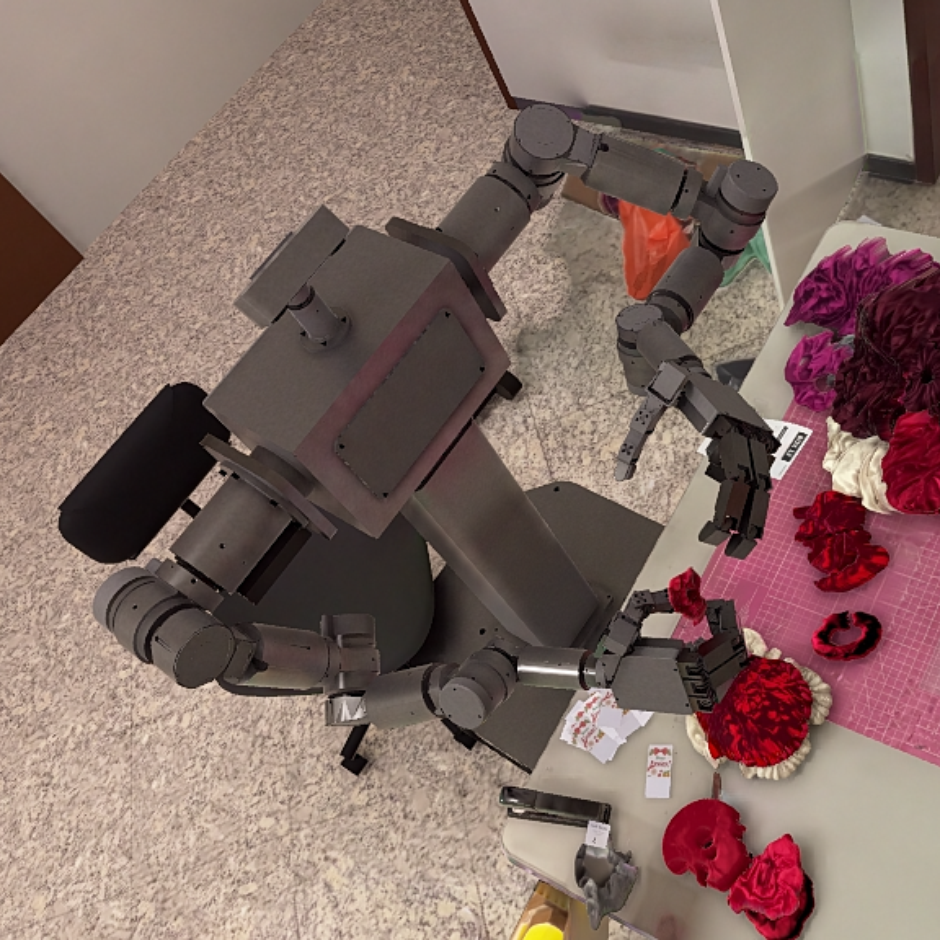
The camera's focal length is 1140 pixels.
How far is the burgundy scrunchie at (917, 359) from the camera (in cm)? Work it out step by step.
True size ≈ 9.9 cm
Edges: (917, 412), (937, 349)
Size in the image = √((937 − 917)² + (412 − 349)²) = 66 px
Distance from the camera = focal length × true size ÷ size in the image = 1140 × 9.9 ÷ 66 = 171.0 cm
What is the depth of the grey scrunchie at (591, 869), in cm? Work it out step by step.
True size ≈ 12.4 cm
Edges: (589, 820), (618, 911)
Size in the image = √((618 − 589)² + (911 − 820)²) = 96 px
Distance from the camera = focal length × true size ÷ size in the image = 1140 × 12.4 ÷ 96 = 147.2 cm
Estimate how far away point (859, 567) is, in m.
1.66
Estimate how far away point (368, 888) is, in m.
2.41
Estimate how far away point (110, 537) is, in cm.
214.9
